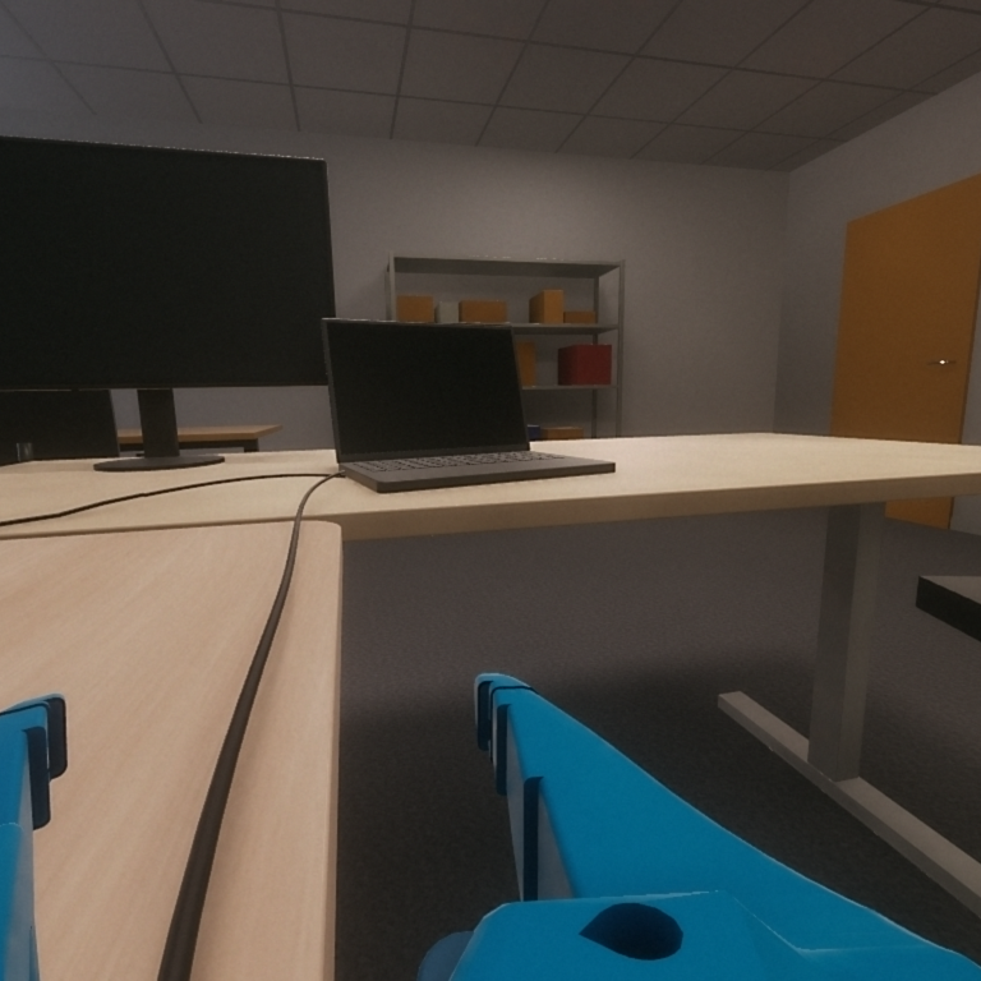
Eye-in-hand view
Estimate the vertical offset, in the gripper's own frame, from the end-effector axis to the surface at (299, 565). Down 1.7 cm.
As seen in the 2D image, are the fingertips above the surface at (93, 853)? Yes.
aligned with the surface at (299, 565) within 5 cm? No.
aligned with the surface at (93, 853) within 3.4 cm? No.
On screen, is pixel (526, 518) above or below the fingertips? Above.
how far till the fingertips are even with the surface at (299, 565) 22.2 cm.
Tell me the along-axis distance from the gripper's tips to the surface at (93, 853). 1.4 cm.
